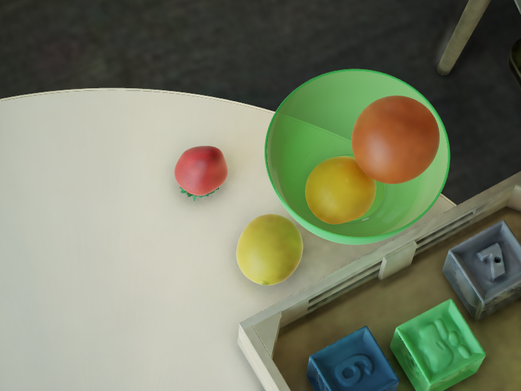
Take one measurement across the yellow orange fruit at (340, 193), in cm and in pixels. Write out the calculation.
Actual span ≈ 5.6 cm
Edges: (316, 167), (361, 215)
Span in the image = sqrt((361 - 316)^2 + (215 - 167)^2) = 66 px
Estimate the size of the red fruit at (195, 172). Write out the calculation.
Actual span ≈ 4.5 cm
Edges: (176, 180), (226, 162)
Span in the image = sqrt((226 - 176)^2 + (180 - 162)^2) = 53 px
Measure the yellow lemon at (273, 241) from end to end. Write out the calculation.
Actual span ≈ 6.0 cm
Edges: (249, 279), (289, 219)
Span in the image = sqrt((289 - 249)^2 + (279 - 219)^2) = 72 px
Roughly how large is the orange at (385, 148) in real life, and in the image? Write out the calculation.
Actual span ≈ 7.4 cm
Edges: (363, 171), (426, 107)
Span in the image = sqrt((426 - 363)^2 + (171 - 107)^2) = 90 px
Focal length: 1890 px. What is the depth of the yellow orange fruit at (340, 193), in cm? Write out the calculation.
Distance = focal length * actual span / span in the image = 1890 * 5.6 / 66 = 160.4 cm
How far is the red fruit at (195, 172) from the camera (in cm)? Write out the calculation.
Distance = focal length * actual span / span in the image = 1890 * 4.5 / 53 = 160.5 cm
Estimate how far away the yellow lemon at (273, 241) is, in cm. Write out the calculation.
Distance = focal length * actual span / span in the image = 1890 * 6.0 / 72 = 157.5 cm
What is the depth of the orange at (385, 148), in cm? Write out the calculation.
Distance = focal length * actual span / span in the image = 1890 * 7.4 / 90 = 155.4 cm
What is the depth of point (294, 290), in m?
1.60
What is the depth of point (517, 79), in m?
1.74
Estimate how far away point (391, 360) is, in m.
1.58
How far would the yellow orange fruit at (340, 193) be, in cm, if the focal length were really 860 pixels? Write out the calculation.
Distance = focal length * actual span / span in the image = 860 * 5.6 / 66 = 73.0 cm
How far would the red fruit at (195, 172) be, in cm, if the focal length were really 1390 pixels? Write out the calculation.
Distance = focal length * actual span / span in the image = 1390 * 4.5 / 53 = 118.0 cm
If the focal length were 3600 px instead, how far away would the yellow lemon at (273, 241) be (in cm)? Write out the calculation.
Distance = focal length * actual span / span in the image = 3600 * 6.0 / 72 = 300.0 cm
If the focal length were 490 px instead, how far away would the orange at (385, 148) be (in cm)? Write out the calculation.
Distance = focal length * actual span / span in the image = 490 * 7.4 / 90 = 40.3 cm
